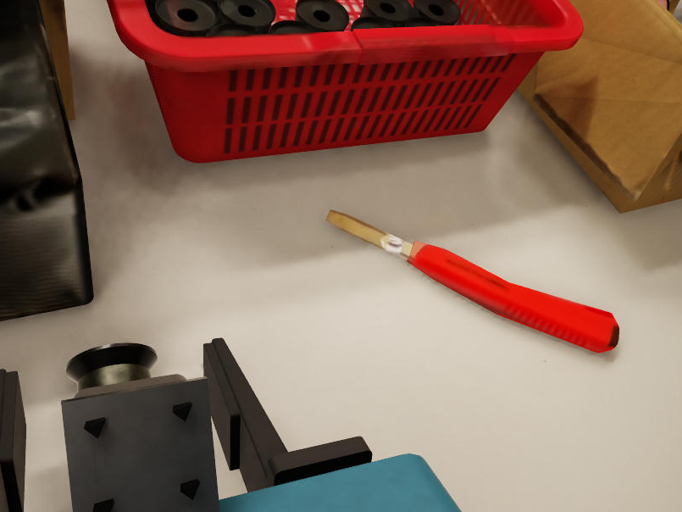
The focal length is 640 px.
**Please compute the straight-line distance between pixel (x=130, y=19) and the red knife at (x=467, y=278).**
about 182 millimeters

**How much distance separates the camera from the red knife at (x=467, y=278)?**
about 310 millimeters

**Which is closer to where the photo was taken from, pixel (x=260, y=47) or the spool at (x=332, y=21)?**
pixel (x=260, y=47)

